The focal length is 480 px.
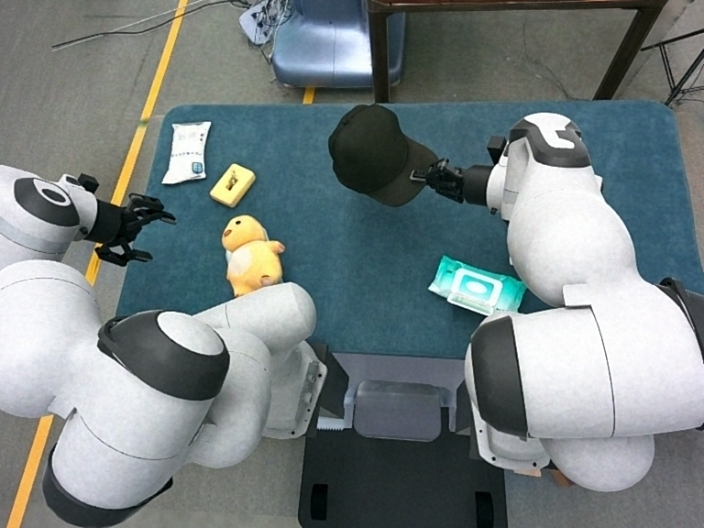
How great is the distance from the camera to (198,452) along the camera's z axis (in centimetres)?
49.9

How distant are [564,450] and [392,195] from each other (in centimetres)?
64.0

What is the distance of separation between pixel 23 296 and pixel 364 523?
4.801ft

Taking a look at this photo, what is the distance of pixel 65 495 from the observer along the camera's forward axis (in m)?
0.423

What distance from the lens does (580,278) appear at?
407 mm

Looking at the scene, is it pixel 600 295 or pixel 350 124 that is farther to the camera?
pixel 350 124

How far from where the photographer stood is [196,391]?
1.388ft

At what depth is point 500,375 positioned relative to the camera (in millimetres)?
389

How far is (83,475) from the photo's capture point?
41.8 cm

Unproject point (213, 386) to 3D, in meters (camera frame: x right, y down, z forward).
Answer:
(-0.126, 0.111, 0.437)

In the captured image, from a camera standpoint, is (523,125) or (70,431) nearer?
(70,431)

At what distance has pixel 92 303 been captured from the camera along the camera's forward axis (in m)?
0.502

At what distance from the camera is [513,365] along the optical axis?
38.6cm

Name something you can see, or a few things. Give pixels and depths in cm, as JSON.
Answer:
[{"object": "yellow plush toy", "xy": [247, 246], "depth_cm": 109.2}, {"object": "white tissue pack", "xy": [183, 139], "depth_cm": 136.0}, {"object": "yellow box", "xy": [232, 194], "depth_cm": 127.7}, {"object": "dark cap", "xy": [381, 142], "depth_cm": 95.0}]

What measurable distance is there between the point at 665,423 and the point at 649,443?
82 mm

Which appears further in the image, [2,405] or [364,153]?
[364,153]

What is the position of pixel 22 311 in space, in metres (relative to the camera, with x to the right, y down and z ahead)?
(-0.300, 0.043, 0.438)

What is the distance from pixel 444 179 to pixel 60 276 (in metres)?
0.651
